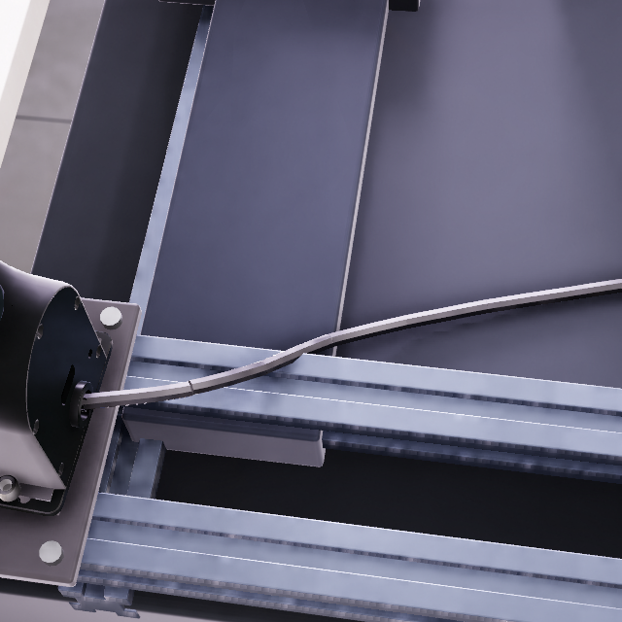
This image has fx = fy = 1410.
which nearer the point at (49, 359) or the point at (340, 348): the point at (49, 359)
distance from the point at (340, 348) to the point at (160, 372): 8 centimetres
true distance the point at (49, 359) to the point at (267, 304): 14 centimetres
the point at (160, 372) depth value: 60 centimetres
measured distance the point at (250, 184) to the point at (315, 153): 3 centimetres
